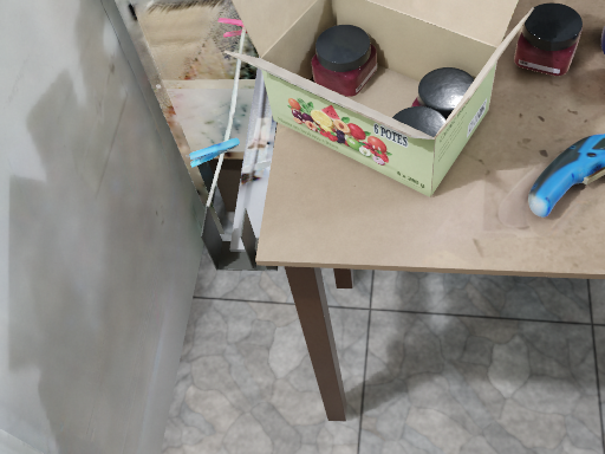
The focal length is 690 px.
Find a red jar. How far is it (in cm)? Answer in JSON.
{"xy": [347, 85], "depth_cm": 108.2}
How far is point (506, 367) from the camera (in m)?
1.823
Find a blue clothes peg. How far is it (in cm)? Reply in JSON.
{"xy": [225, 146], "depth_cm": 102.7}
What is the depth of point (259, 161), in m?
1.135
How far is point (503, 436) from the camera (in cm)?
173.1
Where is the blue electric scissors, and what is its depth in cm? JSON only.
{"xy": [592, 157], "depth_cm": 95.3}
